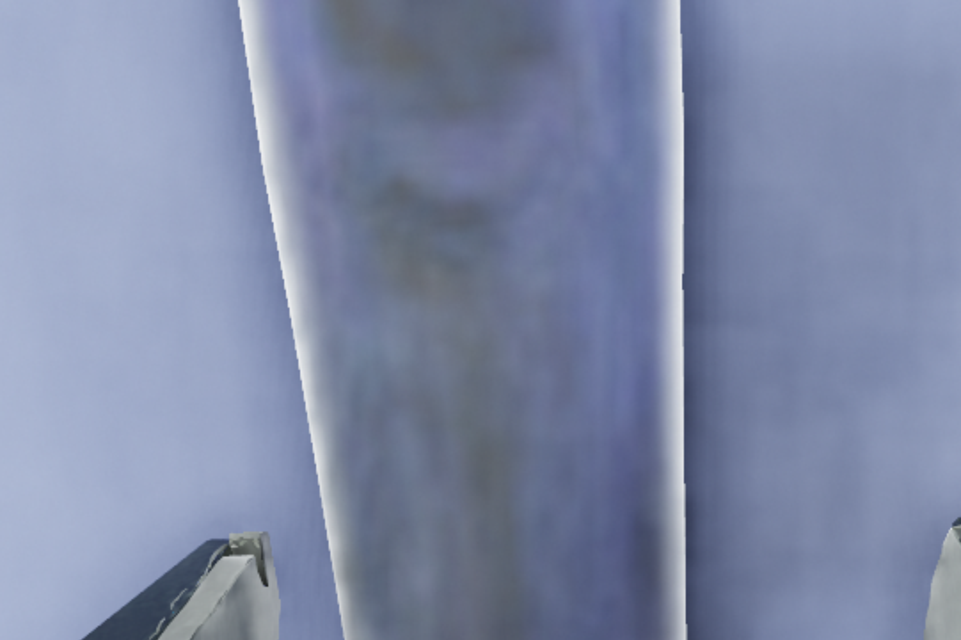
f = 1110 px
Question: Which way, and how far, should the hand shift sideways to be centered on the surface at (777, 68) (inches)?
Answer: right 0.7 inches

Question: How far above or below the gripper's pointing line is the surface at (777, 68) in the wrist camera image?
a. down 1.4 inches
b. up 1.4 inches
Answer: b

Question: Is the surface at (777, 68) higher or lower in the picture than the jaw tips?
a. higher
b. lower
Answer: a

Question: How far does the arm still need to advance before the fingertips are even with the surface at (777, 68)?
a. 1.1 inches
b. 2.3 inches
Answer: a

